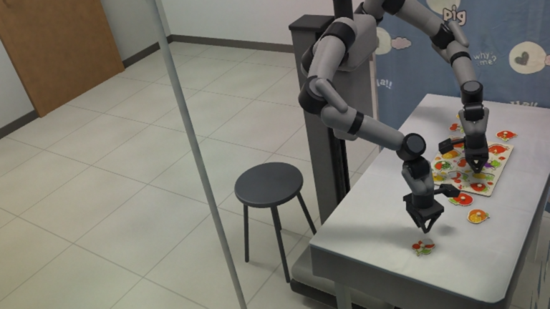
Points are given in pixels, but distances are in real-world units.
Q: How far do you reckon the spot at 314,199 is from the spot at 485,222? Reply in plain English.
A: The straight-line distance between the spot at 314,199 and the spot at 485,222 is 1.46 metres.
Q: Need depth of the spot at 288,269 from the camera. Reply in plain English.
A: The depth of the spot at 288,269 is 2.36 metres.
Q: How far off is the spot at 421,119 from whoever took this picture? Reply in plain English.
A: Looking through the camera, the spot at 421,119 is about 1.99 metres away.
